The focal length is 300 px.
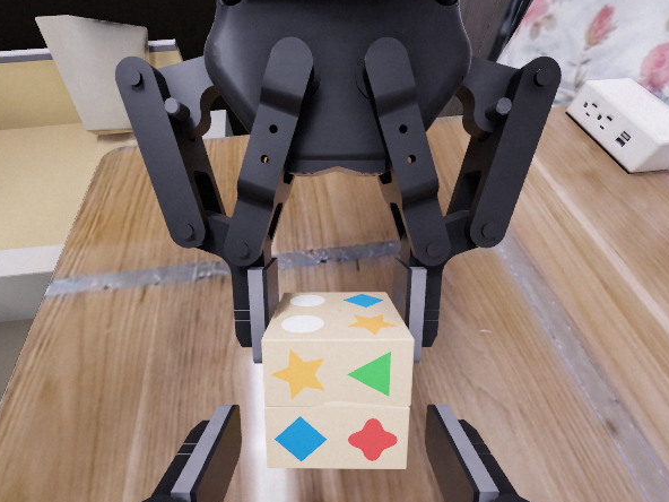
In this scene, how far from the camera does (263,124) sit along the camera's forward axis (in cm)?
9.0

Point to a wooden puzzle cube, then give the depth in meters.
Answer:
(356, 395), 0.098 meters

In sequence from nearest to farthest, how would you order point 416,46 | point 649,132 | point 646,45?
point 416,46 < point 649,132 < point 646,45

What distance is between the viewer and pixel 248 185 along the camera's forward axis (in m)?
0.093

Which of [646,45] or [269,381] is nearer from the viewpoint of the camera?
[269,381]

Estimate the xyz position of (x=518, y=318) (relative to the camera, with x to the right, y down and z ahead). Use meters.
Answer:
(0.165, 0.061, 0.273)

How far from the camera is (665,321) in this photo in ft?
0.898

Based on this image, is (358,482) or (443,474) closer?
(443,474)

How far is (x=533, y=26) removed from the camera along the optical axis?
474mm

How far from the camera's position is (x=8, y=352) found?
1090mm

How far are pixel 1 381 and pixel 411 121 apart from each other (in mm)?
1597

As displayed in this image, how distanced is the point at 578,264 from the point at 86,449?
453mm

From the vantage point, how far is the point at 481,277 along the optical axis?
29.7 cm

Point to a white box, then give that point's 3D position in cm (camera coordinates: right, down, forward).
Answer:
(653, 141), at (36.6, -12.4, 35.5)

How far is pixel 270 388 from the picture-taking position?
9.7 cm

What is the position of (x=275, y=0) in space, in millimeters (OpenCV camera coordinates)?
(-17, -73, 89)

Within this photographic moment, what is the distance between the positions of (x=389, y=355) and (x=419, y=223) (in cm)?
4.4

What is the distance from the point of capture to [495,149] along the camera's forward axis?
98 mm

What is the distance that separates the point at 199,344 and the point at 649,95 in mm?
618
